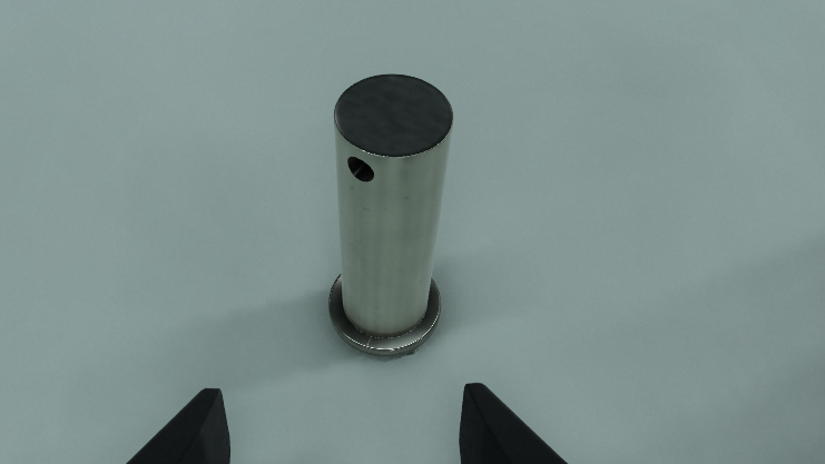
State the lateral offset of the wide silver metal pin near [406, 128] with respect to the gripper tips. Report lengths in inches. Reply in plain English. The left/right displacement of the wide silver metal pin near [406, 128] relative to the tool tip is 0.4 in right.
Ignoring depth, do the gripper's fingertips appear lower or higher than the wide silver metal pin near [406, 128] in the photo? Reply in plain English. The gripper's fingertips are lower in the photo.
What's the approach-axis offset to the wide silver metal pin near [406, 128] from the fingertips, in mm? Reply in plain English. For the fingertips to be even with the wide silver metal pin near [406, 128], the arm must advance 18 mm.
